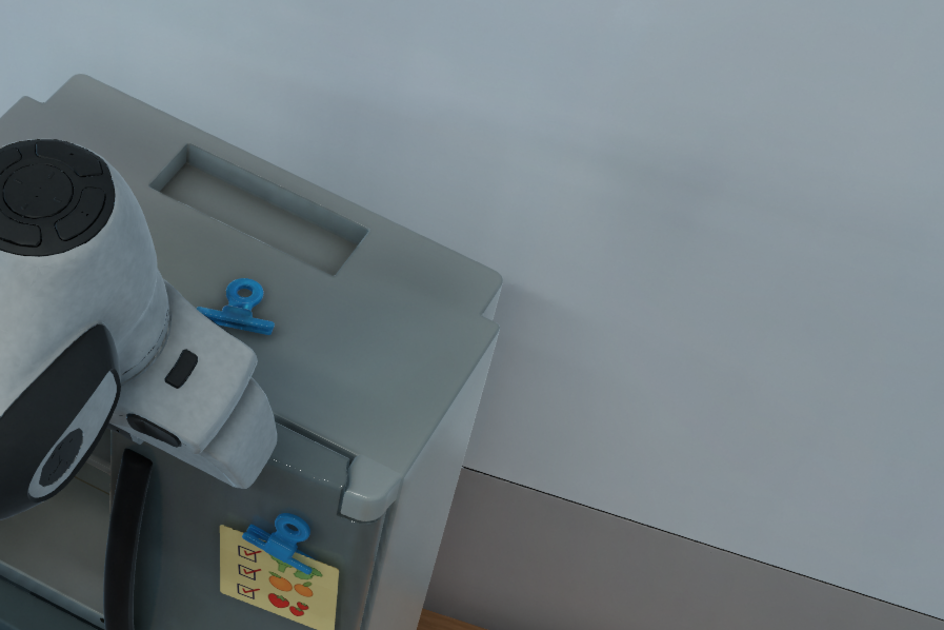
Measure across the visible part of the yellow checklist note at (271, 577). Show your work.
True size ≈ 8.4 cm
Endpoints: (220, 558), (336, 602)
Apparent size = sqrt((336 - 220)^2 + (602 - 558)^2) = 124 px
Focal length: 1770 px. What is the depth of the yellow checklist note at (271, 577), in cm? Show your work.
Distance = focal length * true size / apparent size = 1770 * 8.4 / 124 = 119.9 cm
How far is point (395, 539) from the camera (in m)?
1.186
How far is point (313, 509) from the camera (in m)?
1.116
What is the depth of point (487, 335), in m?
1.194
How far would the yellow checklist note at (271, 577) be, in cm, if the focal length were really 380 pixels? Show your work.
Distance = focal length * true size / apparent size = 380 * 8.4 / 124 = 25.7 cm
